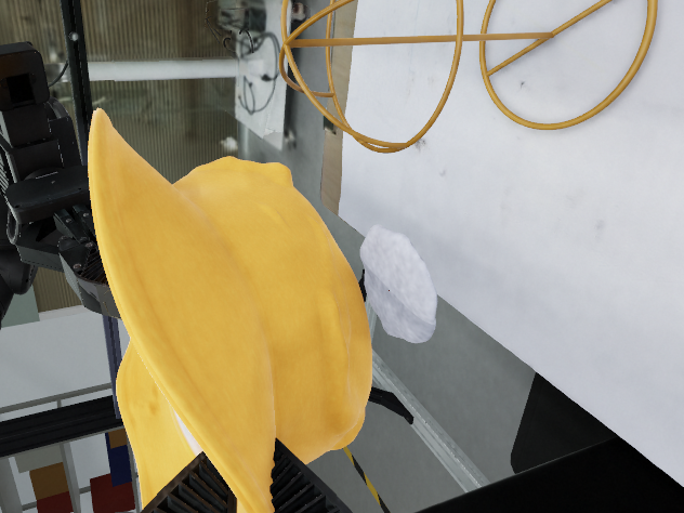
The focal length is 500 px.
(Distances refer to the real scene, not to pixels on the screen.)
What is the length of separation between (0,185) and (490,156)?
501 mm

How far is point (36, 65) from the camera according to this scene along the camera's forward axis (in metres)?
0.332

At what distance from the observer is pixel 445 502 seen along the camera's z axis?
0.676 meters

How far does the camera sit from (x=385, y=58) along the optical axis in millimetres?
659

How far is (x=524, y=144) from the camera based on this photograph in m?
0.509

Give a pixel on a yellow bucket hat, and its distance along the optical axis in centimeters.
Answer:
[206,358], 11.1 centimeters

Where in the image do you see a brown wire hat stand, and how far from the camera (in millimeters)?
(647, 33), 398 millimeters

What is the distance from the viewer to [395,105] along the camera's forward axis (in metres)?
0.659

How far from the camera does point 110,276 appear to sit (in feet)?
0.335

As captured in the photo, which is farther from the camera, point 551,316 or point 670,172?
point 551,316

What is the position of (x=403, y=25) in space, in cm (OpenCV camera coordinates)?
(6.4, -28.2, 62.0)

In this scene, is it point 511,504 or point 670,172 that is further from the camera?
point 511,504

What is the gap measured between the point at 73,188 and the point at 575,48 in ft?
1.388

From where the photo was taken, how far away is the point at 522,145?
20.11 inches

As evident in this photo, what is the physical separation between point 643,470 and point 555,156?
514 millimetres

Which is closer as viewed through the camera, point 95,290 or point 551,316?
point 95,290

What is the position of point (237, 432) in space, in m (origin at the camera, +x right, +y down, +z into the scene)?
(-0.024, 0.038, 0.108)

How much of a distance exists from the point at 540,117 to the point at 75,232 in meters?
0.412

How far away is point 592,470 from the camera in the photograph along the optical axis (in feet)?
2.490
